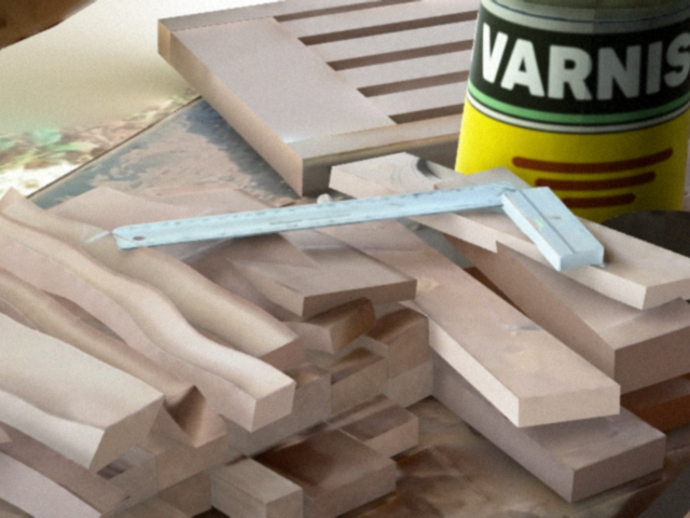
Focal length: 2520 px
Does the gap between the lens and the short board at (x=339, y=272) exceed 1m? Yes
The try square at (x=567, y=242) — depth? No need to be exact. 1.6m
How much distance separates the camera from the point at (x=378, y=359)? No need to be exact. 1.6m
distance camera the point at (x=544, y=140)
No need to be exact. 1.7m
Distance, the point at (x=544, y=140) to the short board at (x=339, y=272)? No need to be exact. 0.2m
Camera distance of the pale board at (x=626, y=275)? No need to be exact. 1.6m
